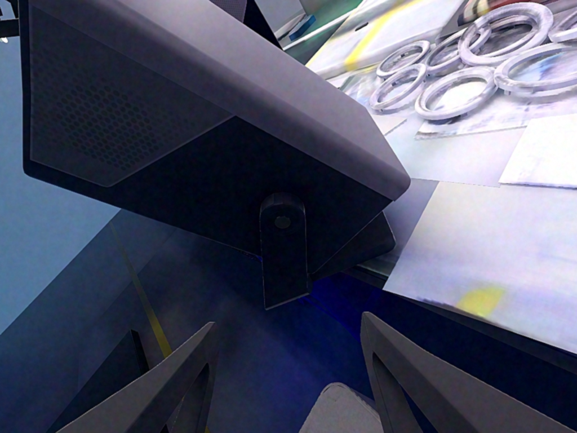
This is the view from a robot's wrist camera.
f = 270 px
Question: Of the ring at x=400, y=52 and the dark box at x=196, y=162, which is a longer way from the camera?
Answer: The ring

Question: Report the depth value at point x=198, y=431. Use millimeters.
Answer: 85 mm

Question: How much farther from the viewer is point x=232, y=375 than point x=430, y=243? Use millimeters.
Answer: 901 mm

